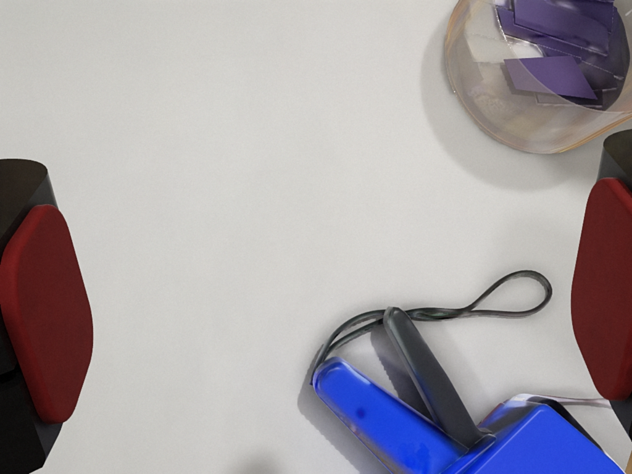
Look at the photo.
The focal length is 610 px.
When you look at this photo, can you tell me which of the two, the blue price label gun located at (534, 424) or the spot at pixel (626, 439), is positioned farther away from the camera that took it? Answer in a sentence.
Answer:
Seen from the camera, of the blue price label gun located at (534, 424) and the spot at pixel (626, 439) the further one is the spot at pixel (626, 439).
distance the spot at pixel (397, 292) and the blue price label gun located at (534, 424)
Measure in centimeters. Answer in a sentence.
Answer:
The straight-line distance between the spot at pixel (397, 292) and the blue price label gun located at (534, 424) is 10.2 cm.
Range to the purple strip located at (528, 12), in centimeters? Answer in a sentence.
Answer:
In this image, the depth of the purple strip located at (528, 12) is roughly 36.2 cm.
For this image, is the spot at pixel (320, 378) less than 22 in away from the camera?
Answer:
Yes
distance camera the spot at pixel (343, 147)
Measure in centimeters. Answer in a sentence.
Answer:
The spot at pixel (343, 147) sits 36.5 cm from the camera.
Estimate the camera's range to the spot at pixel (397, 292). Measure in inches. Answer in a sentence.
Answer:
The spot at pixel (397, 292) has a depth from the camera of 14.2 in.
